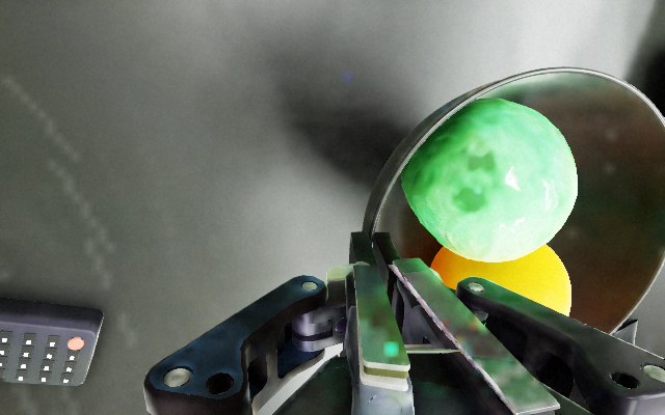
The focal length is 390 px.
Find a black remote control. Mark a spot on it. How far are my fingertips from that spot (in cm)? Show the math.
Where the fingertips would meet: pixel (368, 253), depth ≈ 17.6 cm
Black remote control: pixel (49, 355), depth ≈ 25.2 cm
Forward = object depth - fingertip depth = 25.2 - 17.6 = 7.6 cm
Right of the fingertips ≈ -20.2 cm
Down from the fingertips ≈ 7.6 cm
Straight-line distance = √(forward² + right² + down²) = √(7.6² + (-20.2)² + 7.6²) = 22.9 cm
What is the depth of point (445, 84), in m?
0.270
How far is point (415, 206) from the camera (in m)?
0.187
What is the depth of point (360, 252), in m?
0.153
